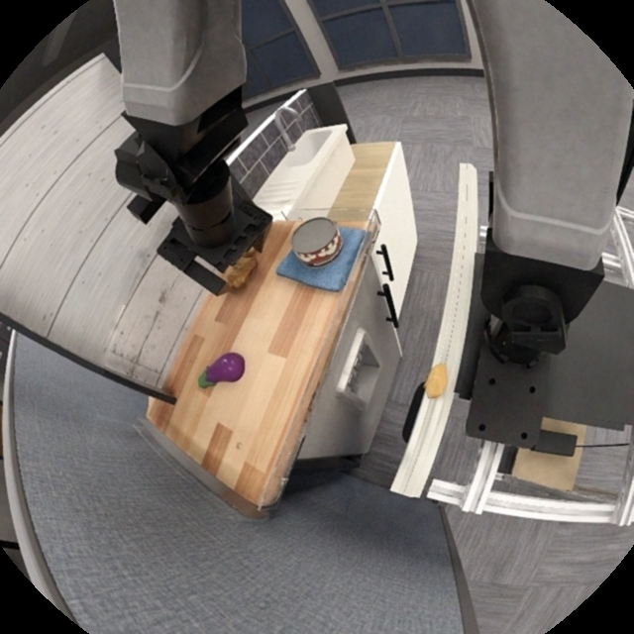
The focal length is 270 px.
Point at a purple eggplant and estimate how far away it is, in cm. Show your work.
Location: (226, 366)
Edge pixels: (217, 357), (223, 382)
Apparent span = √((223 - 217)² + (382 - 357)²) = 26 px
True span ≈ 3.3 cm
Depth = focal length · true span / apparent span = 270 · 3.3 / 26 = 34.3 cm
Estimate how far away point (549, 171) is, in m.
0.059
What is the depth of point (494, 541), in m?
0.470
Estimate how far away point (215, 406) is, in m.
0.324
